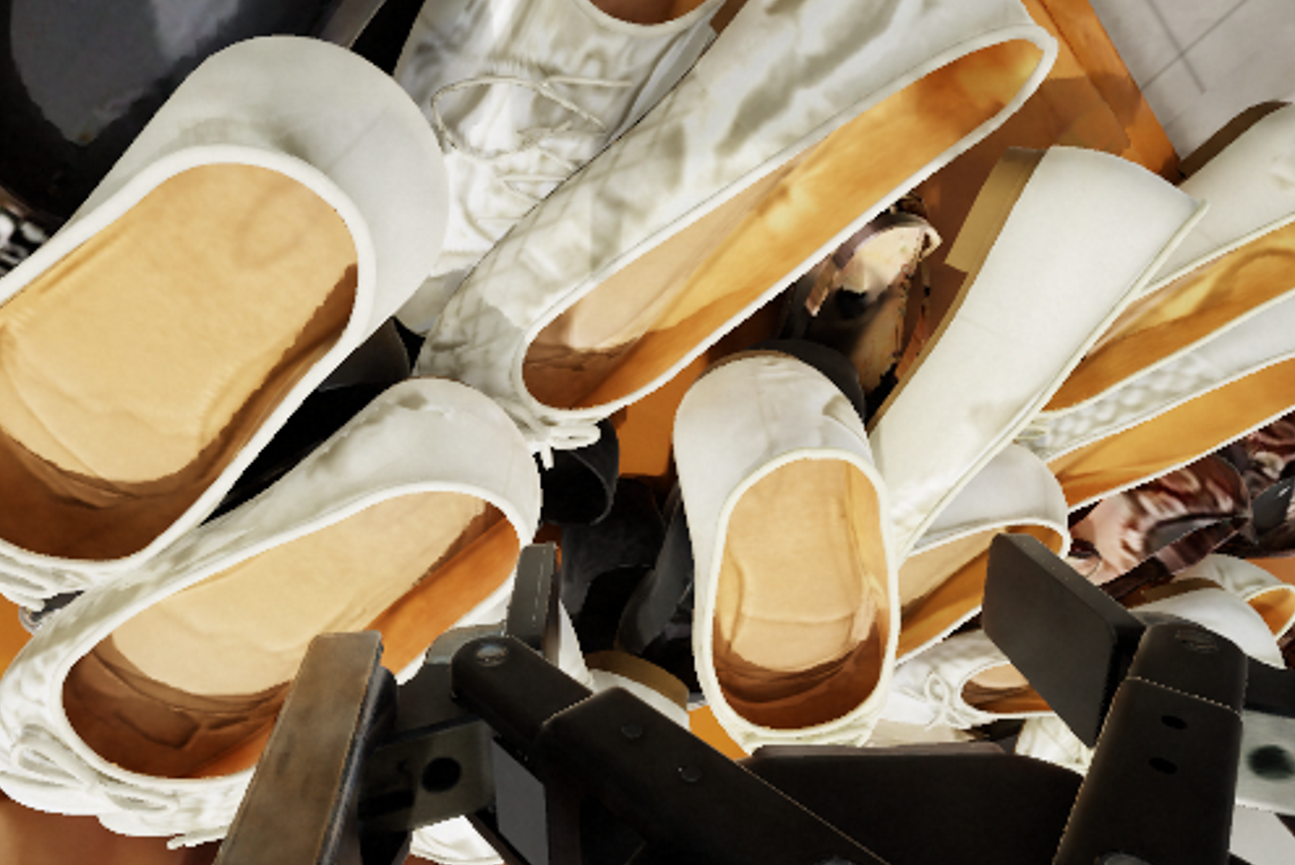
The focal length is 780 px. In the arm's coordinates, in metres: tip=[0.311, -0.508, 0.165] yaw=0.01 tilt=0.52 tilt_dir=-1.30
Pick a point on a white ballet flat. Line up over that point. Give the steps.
White ballet flat: pixel (789, 440)
Going straight down, the gripper lands at: (638, 229)
Gap right in the image ≈ 0.030 m
Gap up in the image ≈ -0.027 m
Image right, in the arm's axes = (cos(yaw), sin(yaw)) = (cos(0.01), sin(0.01)) = (1.000, 0.010)
Image up, in the arm's axes = (-sin(yaw), cos(yaw)) = (-0.010, 1.000)
Move = gap right × image right + gap up × image up = 0.030 × (1.000, 0.010) + (-0.027) × (-0.010, 1.000) = (0.030, -0.027) m
Goal = tip + move = (0.311, -0.508) + (0.030, -0.027) = (0.341, -0.535) m
Distance to move = √(0.030² + (-0.027)²) = 0.040 m
Lined up already (within 0.02 m)? 0.040 ≥ 0.02, so no
